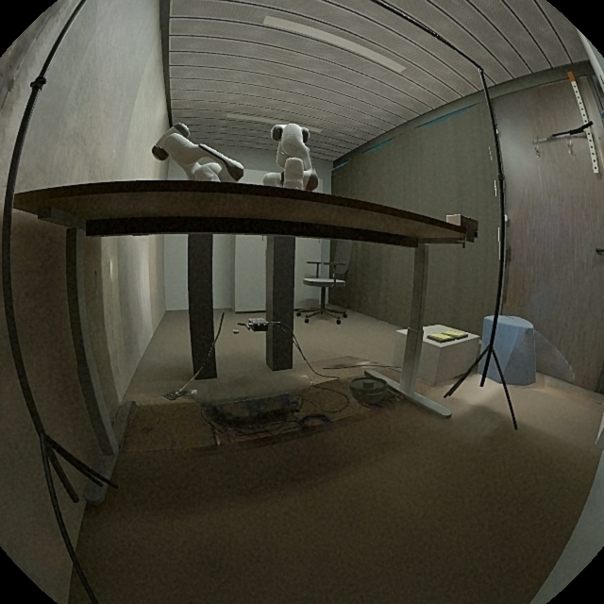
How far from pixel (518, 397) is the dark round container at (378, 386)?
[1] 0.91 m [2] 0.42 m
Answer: 1
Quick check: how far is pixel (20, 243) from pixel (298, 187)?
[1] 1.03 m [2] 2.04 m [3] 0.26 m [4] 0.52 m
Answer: 1
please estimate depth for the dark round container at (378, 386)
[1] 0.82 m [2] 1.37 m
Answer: 2
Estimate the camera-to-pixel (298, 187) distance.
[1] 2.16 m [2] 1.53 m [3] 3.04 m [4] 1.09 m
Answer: 4
